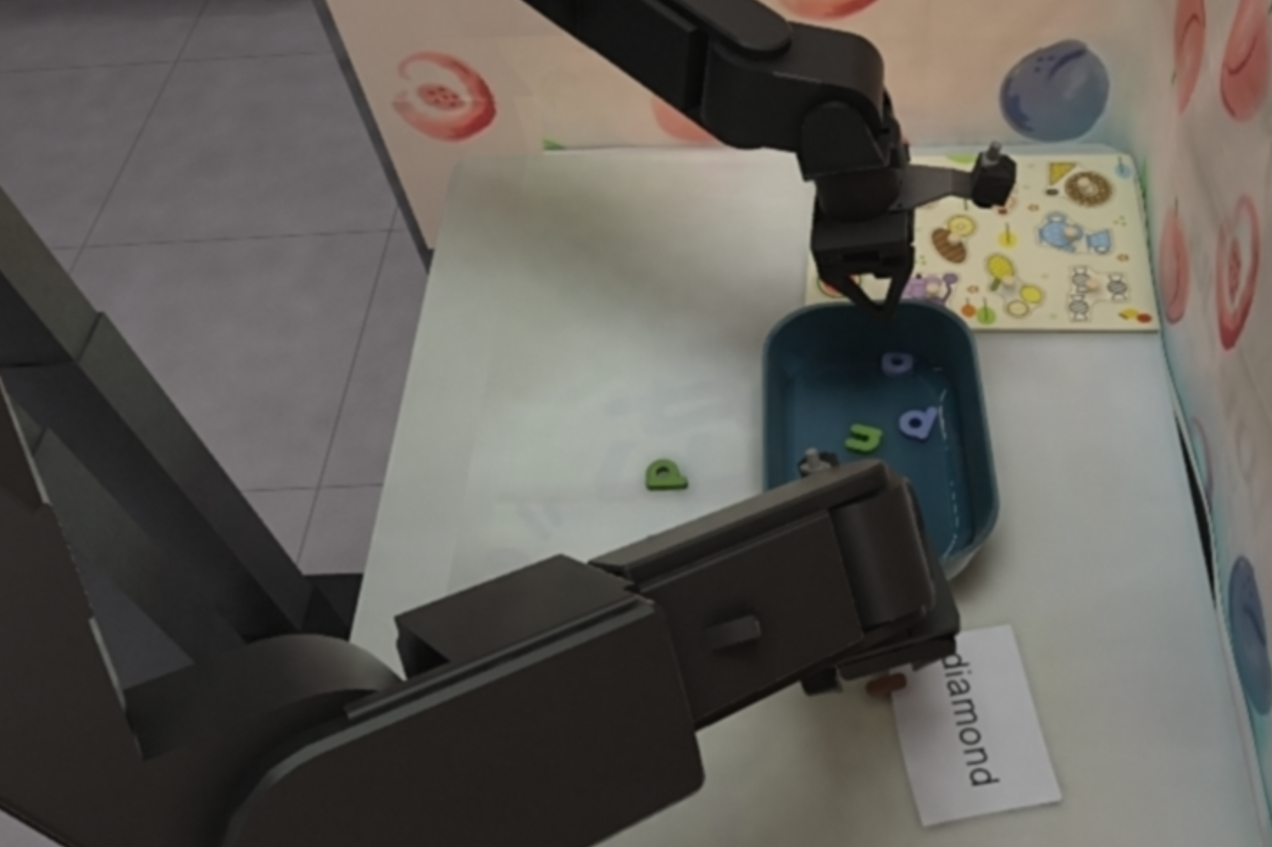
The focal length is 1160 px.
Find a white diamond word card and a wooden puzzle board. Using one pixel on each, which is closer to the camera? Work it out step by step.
White diamond word card: at (964, 744), depth ≈ 74.8 cm
Wooden puzzle board: at (993, 227), depth ≈ 102.9 cm
Compare the depths: 74.8 < 102.9
Closer: white diamond word card
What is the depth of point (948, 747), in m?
0.747
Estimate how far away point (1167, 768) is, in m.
0.733
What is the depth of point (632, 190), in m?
1.096
